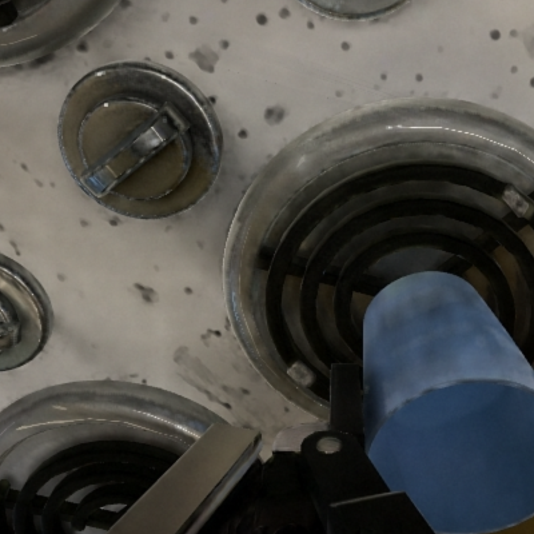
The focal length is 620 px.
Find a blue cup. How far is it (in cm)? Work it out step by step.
Location: (485, 405)
Edges: (372, 300), (524, 520)
Apparent size = sqrt((524 - 372)^2 + (520 - 300)^2) = 267 px
Actual size ≈ 7.0 cm
Depth = focal length * actual size / apparent size = 620 * 7.0 / 267 = 16.3 cm
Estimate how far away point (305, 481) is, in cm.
11.3
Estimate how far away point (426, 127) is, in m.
0.189
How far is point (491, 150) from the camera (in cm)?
19.1
